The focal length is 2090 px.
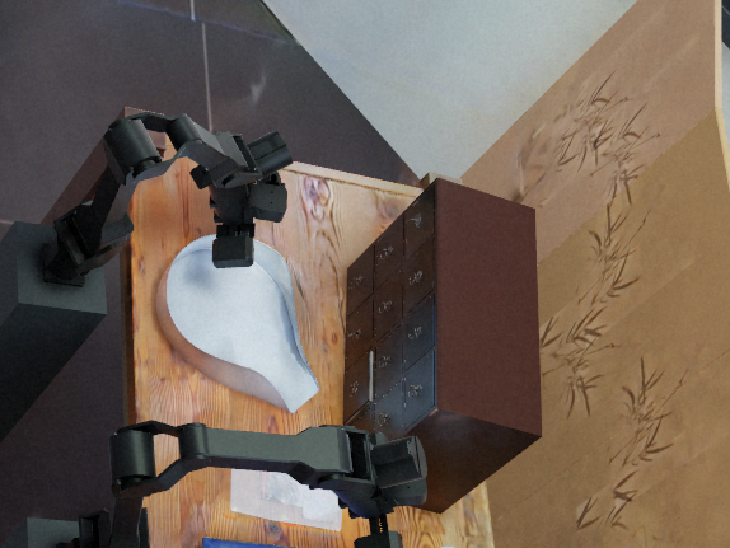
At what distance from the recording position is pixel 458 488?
10.430 ft

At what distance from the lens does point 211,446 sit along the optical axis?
2582mm

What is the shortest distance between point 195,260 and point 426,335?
1.394 ft

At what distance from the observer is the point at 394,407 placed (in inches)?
121.68

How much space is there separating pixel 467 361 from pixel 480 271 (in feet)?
0.538

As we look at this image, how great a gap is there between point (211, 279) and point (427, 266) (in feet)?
1.193

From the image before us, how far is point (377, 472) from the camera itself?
269.2 cm

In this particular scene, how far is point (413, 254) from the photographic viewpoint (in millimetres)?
3176

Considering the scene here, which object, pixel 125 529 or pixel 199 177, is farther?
pixel 199 177

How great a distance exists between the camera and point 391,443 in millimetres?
2705

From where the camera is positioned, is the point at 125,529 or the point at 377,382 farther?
the point at 377,382

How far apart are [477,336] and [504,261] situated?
0.504ft

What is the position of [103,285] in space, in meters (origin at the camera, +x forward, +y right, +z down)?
(3.161, -0.396, 0.017)

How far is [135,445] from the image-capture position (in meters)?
2.593

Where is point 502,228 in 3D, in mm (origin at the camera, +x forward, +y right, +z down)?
(3190, 211, -70)

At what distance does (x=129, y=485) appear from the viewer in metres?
2.579

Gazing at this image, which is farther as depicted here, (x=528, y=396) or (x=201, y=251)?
(x=201, y=251)
